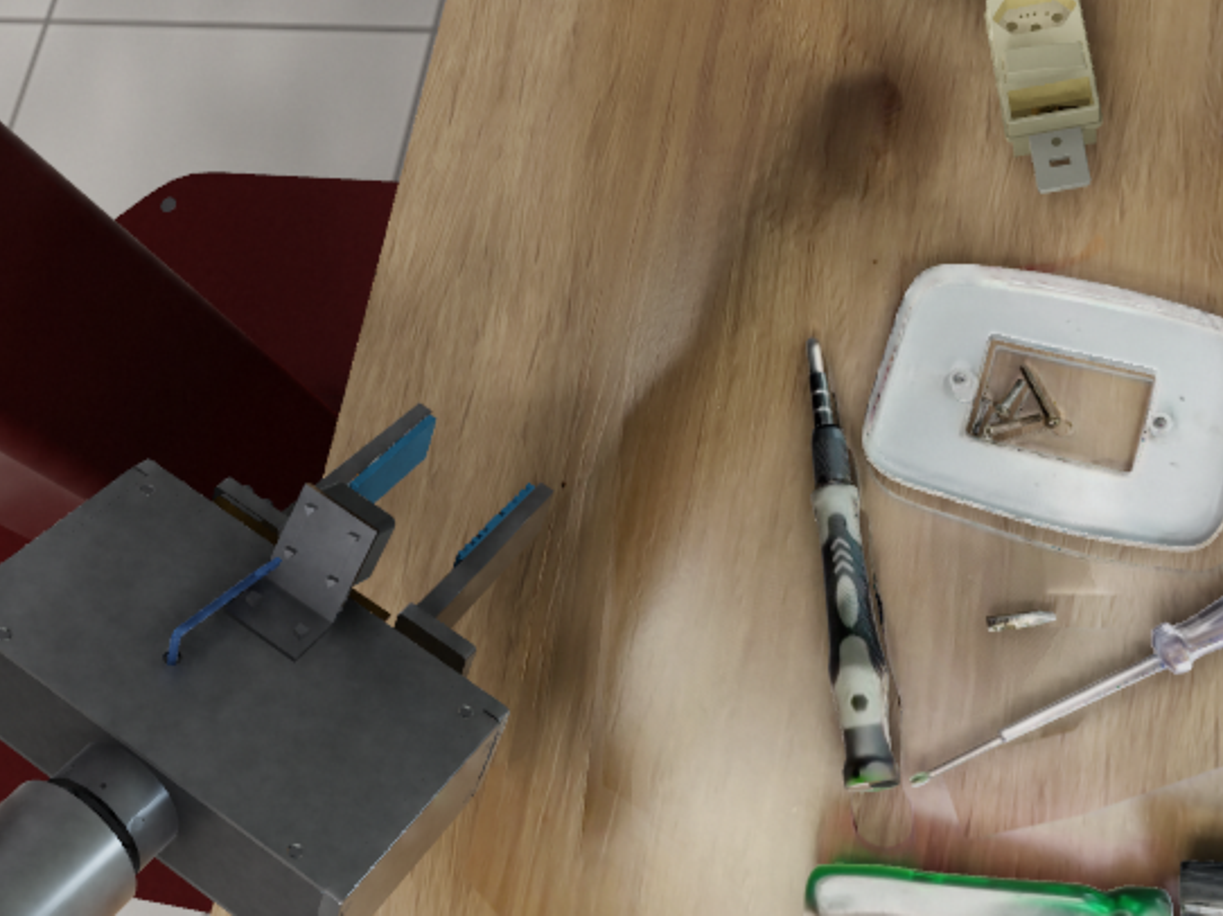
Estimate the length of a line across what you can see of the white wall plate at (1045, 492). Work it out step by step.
True size ~ 9.3 cm
Edge pixels: (1032, 525), (1093, 282)
Size in pixels = sqrt((1093 - 1032)**2 + (525 - 282)**2) = 251 px
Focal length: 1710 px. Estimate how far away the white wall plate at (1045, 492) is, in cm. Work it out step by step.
Distance = focal length * true size / size in pixels = 1710 * 9.3 / 251 = 63.4 cm
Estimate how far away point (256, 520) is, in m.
0.543
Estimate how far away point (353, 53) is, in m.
1.697
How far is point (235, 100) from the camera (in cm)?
171.2
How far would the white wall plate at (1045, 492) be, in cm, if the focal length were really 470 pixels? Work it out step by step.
Distance = focal length * true size / size in pixels = 470 * 9.3 / 251 = 17.4 cm
